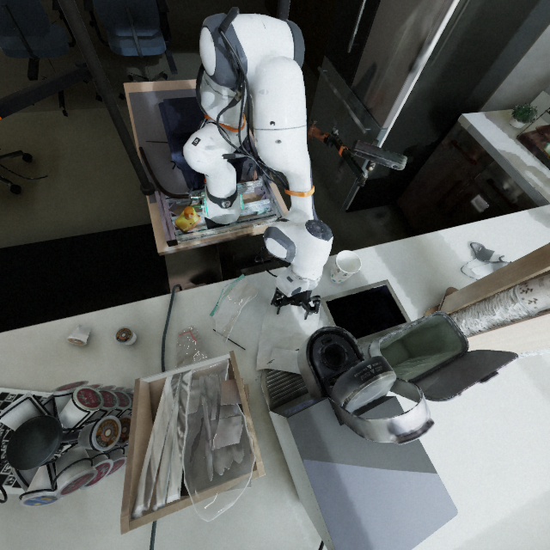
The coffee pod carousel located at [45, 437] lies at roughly 36.3 cm from the camera.
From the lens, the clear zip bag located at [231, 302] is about 77.9 cm away.
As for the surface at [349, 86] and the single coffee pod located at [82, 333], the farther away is the surface at [349, 86].
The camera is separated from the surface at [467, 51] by 128.7 cm.
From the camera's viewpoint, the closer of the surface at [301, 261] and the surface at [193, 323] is the surface at [301, 261].
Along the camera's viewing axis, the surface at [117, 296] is 168.3 cm out.
